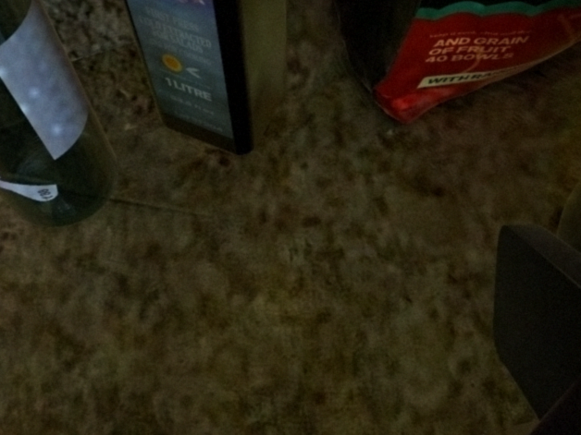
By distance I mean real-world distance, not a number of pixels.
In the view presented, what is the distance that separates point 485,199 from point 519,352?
0.354m

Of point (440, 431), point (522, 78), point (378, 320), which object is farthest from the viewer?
point (522, 78)

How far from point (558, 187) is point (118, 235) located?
29.7 centimetres

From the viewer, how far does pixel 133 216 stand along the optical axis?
42.8 centimetres

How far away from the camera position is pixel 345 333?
1.293 feet

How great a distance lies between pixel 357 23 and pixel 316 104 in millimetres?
65

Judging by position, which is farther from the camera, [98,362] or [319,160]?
[319,160]

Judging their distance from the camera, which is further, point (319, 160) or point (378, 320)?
point (319, 160)

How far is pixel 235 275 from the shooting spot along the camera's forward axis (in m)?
0.410

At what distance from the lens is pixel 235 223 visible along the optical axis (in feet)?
1.396

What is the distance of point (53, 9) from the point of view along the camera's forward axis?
0.435 meters

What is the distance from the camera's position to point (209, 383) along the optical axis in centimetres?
38.2

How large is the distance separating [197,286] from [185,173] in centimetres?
8.3

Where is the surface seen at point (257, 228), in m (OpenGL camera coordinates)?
(-0.022, -0.007, -0.424)

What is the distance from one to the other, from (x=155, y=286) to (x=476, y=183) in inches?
8.83

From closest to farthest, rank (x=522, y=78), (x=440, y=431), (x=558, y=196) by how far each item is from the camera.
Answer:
(x=440, y=431)
(x=558, y=196)
(x=522, y=78)

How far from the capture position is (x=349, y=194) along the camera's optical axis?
1.427ft

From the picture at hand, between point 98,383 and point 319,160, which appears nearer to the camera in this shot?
point 98,383

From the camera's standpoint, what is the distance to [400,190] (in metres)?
0.436

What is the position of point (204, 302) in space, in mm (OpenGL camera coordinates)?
(-53, -53, -403)

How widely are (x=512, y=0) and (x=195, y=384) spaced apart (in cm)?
28.9

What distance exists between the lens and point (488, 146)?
451mm

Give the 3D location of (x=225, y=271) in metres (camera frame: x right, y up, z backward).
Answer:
(-0.042, -0.034, -0.412)
